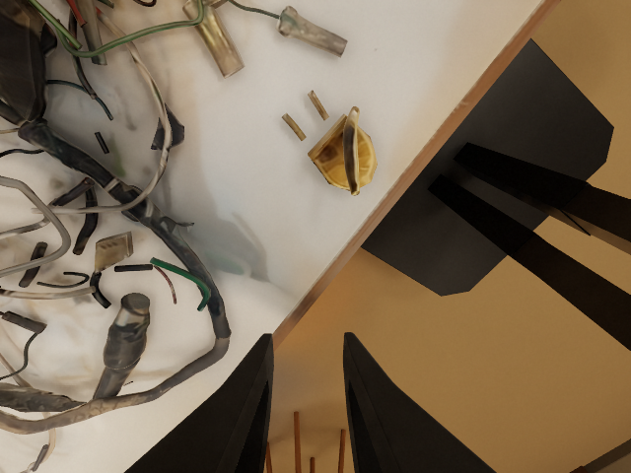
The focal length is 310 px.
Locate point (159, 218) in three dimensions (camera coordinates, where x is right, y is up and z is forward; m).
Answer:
(-0.099, 0.012, 0.195)

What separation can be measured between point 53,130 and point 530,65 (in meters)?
0.870

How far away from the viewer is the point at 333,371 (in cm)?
143.8

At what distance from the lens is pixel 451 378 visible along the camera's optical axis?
1501 mm

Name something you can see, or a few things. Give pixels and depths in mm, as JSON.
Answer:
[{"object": "wiring harness branch", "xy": [177, 247], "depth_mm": 204}, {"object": "wooden stool", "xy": [296, 431], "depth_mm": 1474}, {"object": "yellow connector", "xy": [333, 159], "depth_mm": 184}]

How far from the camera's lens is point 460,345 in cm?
140.3

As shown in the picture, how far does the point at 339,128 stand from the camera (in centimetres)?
17.7

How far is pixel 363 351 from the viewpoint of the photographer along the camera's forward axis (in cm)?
9.0

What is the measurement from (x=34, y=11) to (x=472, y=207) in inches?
25.69

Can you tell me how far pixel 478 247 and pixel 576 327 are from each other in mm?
948

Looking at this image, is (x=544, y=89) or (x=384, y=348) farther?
(x=384, y=348)

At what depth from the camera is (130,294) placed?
0.227 metres

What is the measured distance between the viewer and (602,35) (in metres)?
0.883

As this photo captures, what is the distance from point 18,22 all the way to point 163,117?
0.072m

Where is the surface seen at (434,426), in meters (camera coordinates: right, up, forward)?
(0.023, -0.036, 0.058)

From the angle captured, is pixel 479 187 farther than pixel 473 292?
No

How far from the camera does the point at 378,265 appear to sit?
3.910ft
